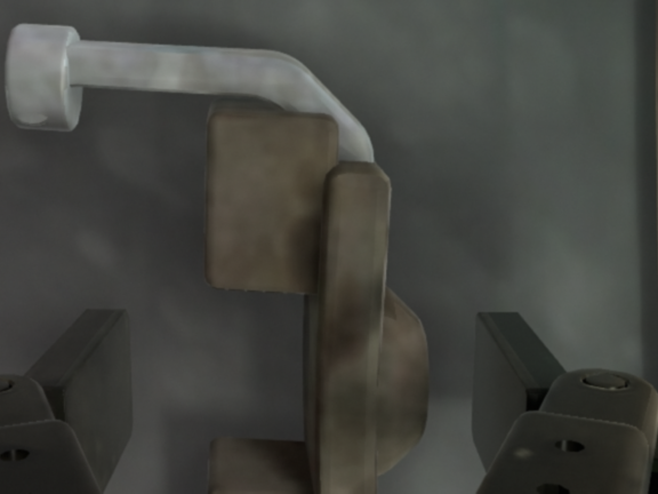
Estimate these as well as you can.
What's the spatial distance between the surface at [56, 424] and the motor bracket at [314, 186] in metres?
0.057 meters
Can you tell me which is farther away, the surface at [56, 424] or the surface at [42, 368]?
the surface at [42, 368]
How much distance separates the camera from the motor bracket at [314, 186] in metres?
0.134 meters
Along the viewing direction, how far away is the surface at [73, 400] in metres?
0.119 meters
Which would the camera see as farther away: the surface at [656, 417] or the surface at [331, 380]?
the surface at [331, 380]
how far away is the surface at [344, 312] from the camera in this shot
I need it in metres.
0.134 meters
